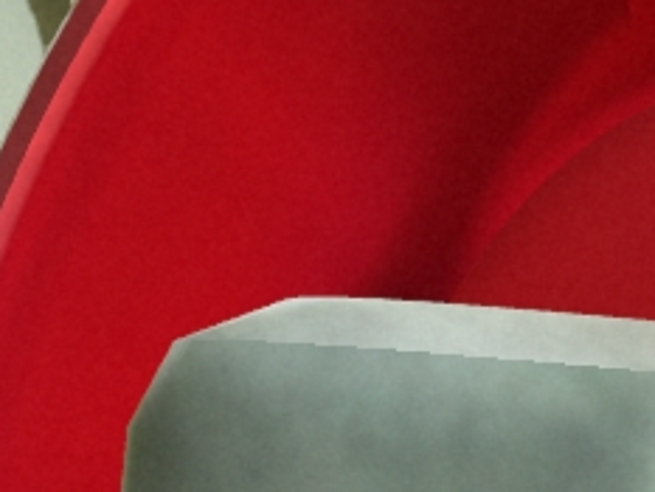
Pixel column 372, row 209 appears at a camera distance of 216 mm.
For pixel column 57, row 409 versus pixel column 428, row 451, closer to the camera is pixel column 428, row 451.
Measured point to point, pixel column 150, row 358 and pixel column 431, row 403 are 107 mm apart.
The range offset of pixel column 633, row 23 beyond pixel column 431, row 403 is 138 mm.
Going straight from pixel column 372, row 209 to pixel column 428, row 451 covers 134 mm.
Pixel column 130, row 397 appears at a camera distance of 187 mm.
Looking through the camera, pixel column 150, row 358 is about 188 mm away.
